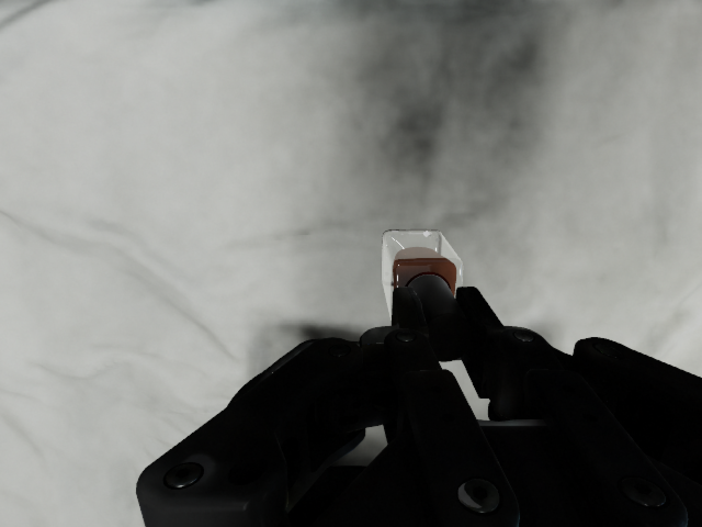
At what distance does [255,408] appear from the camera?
97mm

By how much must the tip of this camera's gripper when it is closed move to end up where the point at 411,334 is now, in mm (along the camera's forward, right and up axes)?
(-46, -13, -1)

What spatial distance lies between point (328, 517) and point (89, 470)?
360 millimetres

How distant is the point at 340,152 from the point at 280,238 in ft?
0.208

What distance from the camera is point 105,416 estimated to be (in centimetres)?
34.2

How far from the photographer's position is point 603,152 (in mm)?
276

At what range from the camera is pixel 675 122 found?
0.901 ft

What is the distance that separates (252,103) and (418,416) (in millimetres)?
221

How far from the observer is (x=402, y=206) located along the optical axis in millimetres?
291

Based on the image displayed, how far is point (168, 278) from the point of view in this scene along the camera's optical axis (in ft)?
0.967

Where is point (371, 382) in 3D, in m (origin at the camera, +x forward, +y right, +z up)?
(0.120, 0.005, -0.030)

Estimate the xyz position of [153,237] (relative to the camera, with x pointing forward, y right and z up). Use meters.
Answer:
(0.290, -0.120, 0.016)

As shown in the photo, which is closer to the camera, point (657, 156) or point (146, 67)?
point (146, 67)

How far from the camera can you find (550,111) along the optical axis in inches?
10.46

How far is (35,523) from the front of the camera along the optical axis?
37.3cm

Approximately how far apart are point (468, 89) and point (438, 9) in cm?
4.4

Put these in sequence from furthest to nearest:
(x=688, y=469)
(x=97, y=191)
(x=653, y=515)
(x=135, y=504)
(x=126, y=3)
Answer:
1. (x=135, y=504)
2. (x=97, y=191)
3. (x=126, y=3)
4. (x=688, y=469)
5. (x=653, y=515)

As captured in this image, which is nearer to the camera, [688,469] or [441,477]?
[441,477]

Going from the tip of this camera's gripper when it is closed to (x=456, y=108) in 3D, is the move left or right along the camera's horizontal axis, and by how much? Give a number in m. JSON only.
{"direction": "right", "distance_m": 0.030}

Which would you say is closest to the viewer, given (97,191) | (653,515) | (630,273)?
(653,515)

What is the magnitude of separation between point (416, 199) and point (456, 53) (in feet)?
0.271

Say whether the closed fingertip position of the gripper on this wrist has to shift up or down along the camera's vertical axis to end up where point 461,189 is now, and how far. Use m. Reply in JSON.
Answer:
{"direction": "up", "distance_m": 0.062}

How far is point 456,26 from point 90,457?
376 millimetres

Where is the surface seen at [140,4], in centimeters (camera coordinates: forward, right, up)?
(24.4, -10.7, 13.1)

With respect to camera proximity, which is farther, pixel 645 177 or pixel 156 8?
pixel 645 177

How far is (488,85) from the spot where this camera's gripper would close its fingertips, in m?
0.154

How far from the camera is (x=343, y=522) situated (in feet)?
0.243
